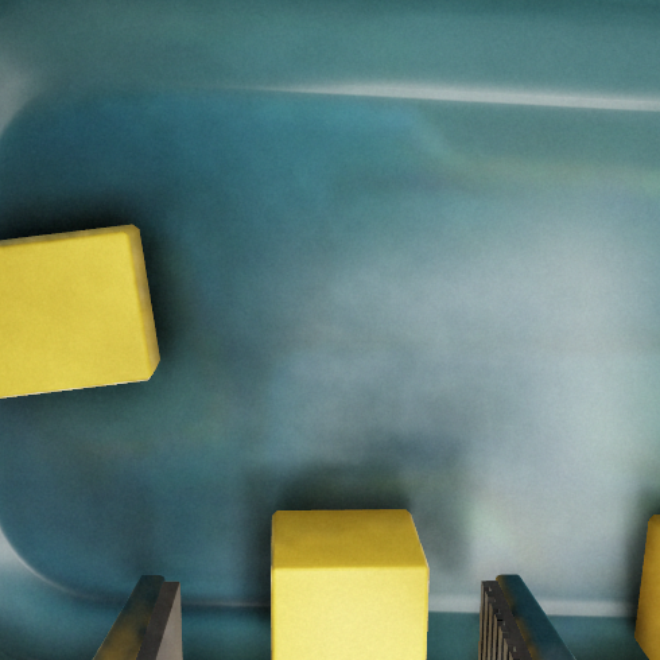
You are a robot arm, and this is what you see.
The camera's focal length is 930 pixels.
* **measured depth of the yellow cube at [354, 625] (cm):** 17.1
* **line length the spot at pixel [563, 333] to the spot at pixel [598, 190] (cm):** 2.9
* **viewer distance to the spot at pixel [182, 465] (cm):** 19.1
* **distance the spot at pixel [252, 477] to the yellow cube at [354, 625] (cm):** 3.8
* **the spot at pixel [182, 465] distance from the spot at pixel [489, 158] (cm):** 8.7
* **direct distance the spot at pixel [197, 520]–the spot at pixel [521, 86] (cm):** 10.8
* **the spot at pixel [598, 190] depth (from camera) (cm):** 18.3
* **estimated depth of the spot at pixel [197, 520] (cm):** 19.3
